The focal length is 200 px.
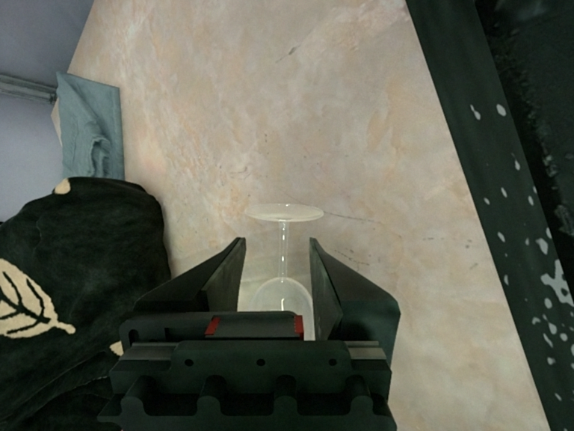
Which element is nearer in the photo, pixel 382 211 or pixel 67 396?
pixel 382 211

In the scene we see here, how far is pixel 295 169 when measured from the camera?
20.3 centimetres

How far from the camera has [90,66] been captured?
14.33 inches

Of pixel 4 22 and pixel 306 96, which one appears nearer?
pixel 306 96

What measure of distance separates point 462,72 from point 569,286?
152 millimetres

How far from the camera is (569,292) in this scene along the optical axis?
12.7 cm

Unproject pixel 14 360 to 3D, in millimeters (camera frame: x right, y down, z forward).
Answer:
(-317, 168, 238)

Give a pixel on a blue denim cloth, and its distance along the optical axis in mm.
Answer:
(95,116), 369 mm

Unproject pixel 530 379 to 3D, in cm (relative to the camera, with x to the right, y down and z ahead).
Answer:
(17.1, 11.5, 14.3)

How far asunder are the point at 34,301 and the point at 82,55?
0.42m

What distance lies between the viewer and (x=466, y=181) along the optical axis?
141 mm

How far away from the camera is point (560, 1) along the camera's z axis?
0.11m

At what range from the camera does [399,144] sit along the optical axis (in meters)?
0.16

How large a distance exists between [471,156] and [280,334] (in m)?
0.17

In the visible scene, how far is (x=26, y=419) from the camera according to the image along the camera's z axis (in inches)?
9.27

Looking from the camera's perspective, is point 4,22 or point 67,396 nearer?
point 67,396

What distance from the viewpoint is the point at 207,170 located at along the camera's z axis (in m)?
0.27

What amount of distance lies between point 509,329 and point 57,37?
816 mm
